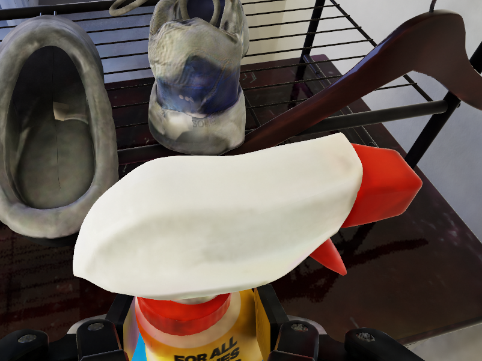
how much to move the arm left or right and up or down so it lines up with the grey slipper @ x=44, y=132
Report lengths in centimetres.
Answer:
Before approaching the grey slipper @ x=44, y=132, the arm must first move 12.5cm to the left and 7.8cm up.
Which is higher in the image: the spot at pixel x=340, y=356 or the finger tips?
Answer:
The finger tips are higher in the image.
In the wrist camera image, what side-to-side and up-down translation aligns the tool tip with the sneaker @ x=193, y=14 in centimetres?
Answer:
Aiming the tool tip at the sneaker @ x=193, y=14 without moving forward requires 0.4cm to the left and 19.0cm up.
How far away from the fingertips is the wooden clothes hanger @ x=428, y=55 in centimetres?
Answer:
Distance from the claw tips to the wooden clothes hanger @ x=428, y=55 is estimated at 27.1cm.
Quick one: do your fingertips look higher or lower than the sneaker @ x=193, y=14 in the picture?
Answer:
In the picture, the fingertips appear lower than the sneaker @ x=193, y=14.
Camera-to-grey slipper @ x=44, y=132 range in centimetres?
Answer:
In this image, the depth of the grey slipper @ x=44, y=132 is roughly 30.8cm.
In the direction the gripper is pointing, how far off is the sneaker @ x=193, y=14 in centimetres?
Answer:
The approach-axis offset between the TCP and the sneaker @ x=193, y=14 is 21.2cm.
